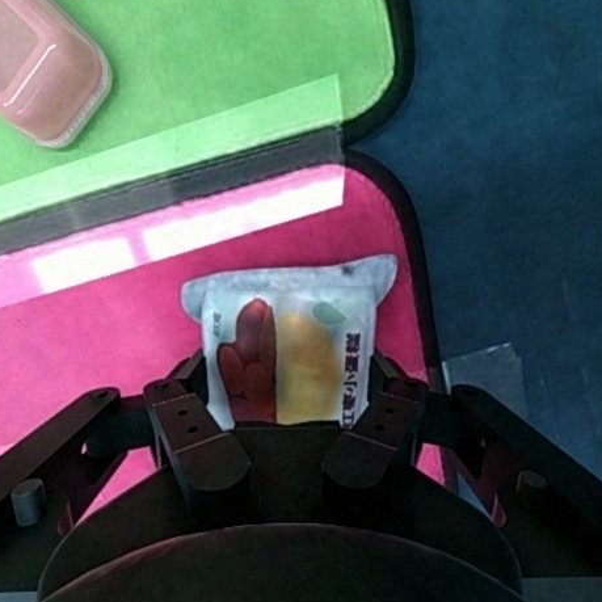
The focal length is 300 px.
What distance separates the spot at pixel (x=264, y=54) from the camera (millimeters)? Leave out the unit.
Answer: 134
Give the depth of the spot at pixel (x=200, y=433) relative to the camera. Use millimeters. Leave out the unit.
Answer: 71
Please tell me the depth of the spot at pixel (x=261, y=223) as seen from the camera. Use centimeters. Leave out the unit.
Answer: 14.9
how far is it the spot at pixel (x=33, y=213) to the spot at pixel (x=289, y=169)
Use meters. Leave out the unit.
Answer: 0.126
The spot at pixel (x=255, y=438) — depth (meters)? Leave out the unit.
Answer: 0.078
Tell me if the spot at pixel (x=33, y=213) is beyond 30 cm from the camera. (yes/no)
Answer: No
